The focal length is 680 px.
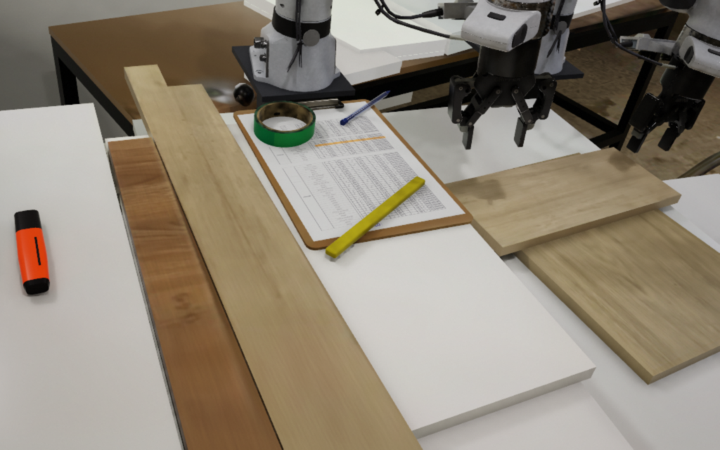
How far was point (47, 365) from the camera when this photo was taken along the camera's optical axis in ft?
1.931

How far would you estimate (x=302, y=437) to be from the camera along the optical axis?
562 mm

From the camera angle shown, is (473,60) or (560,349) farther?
(473,60)

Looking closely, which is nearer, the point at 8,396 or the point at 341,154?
the point at 8,396

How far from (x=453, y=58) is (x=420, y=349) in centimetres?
150.8

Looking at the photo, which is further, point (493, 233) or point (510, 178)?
point (510, 178)

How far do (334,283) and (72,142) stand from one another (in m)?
0.394

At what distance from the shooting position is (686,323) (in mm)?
960

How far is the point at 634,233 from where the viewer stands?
3.672 ft

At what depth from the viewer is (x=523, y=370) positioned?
67.7 cm

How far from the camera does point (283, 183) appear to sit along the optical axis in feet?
2.846

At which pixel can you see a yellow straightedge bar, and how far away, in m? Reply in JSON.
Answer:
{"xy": [335, 246], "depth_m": 0.768}

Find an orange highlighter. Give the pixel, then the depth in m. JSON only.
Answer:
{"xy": [32, 249], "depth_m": 0.673}

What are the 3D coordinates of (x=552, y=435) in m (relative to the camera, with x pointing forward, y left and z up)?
(0.642, -0.181, -0.199)

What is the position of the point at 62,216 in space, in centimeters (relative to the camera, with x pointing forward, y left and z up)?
(74.7, 32.7, 1.0)

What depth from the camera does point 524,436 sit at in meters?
0.637

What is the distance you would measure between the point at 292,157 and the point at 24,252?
1.199 ft

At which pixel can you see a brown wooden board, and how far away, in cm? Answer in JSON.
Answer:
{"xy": [211, 367], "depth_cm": 60.7}

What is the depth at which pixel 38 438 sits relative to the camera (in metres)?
0.534

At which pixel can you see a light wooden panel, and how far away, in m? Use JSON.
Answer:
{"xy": [536, 191], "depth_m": 1.145}

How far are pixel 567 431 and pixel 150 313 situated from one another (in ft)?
1.366
